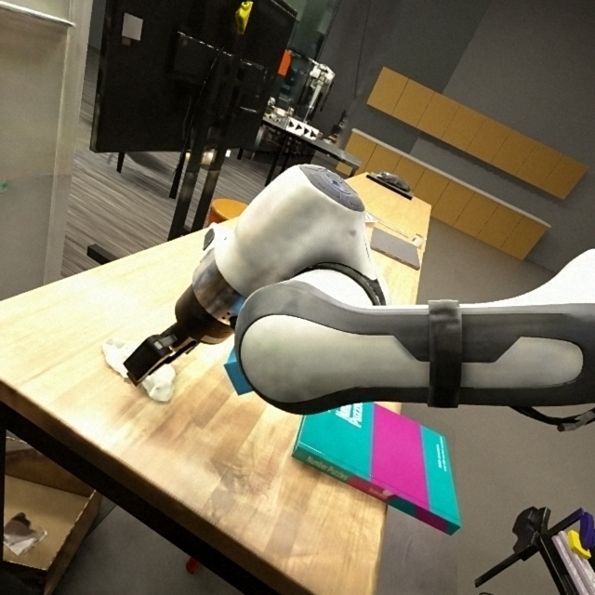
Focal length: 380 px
From where the picture was taken, pixel <81, 334> is about fifty-three centimetres away.
The distance from pixel <504, 575> to pixel <436, 538> is thirty-two centimetres.
Of pixel <436, 538> and pixel <526, 389>, the shallower in depth is pixel <526, 389>.
From the viewpoint of this photo, pixel <220, 97> is two hundred nine centimetres away.
The nearer to the camera, of pixel <19, 49> and pixel <504, 575>, is pixel <19, 49>.
The estimated depth of pixel <201, 126> from the camera is two hundred five centimetres.
